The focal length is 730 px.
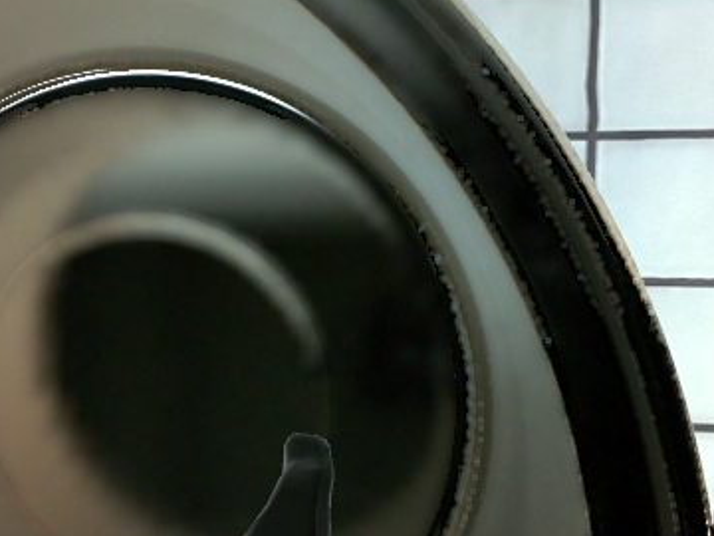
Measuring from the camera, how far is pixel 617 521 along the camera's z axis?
8.6cm

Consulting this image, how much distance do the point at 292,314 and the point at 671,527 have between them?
13.9 centimetres

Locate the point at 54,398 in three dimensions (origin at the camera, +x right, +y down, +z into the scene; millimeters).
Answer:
(-92, 40, 217)

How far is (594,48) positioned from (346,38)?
0.135 meters

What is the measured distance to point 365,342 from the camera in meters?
0.208

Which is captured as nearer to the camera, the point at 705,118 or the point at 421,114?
the point at 421,114

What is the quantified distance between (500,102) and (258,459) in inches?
6.24

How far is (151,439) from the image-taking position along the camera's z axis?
21.5 cm

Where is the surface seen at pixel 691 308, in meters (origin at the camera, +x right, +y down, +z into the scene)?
(0.089, 0.011, 0.202)

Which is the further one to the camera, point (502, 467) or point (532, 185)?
point (502, 467)

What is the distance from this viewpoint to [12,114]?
213 millimetres

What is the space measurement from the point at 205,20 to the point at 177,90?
53 mm

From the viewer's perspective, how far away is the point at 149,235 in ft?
0.694

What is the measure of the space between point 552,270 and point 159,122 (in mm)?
154

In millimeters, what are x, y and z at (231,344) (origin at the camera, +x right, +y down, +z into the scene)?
(-37, 22, 211)

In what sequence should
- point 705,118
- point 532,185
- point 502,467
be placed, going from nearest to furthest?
1. point 532,185
2. point 502,467
3. point 705,118

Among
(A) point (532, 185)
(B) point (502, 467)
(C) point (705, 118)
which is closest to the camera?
(A) point (532, 185)

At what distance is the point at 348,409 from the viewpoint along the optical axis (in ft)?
0.689

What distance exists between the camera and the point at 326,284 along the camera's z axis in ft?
0.684

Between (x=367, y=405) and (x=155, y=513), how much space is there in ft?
0.238

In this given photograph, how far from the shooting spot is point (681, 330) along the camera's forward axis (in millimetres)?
203

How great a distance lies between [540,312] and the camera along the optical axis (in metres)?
0.086
